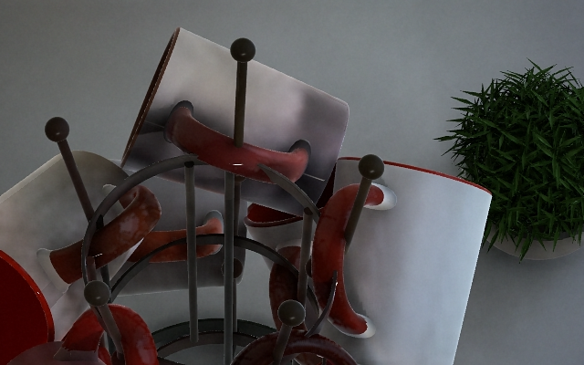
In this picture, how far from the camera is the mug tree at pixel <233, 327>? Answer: 1.45 meters
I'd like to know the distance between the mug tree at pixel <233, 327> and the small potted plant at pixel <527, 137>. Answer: 0.22 meters
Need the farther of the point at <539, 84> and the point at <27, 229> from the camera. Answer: the point at <539, 84>
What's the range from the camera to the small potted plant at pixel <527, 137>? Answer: 1.47 meters
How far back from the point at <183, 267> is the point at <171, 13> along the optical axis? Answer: 0.24 meters
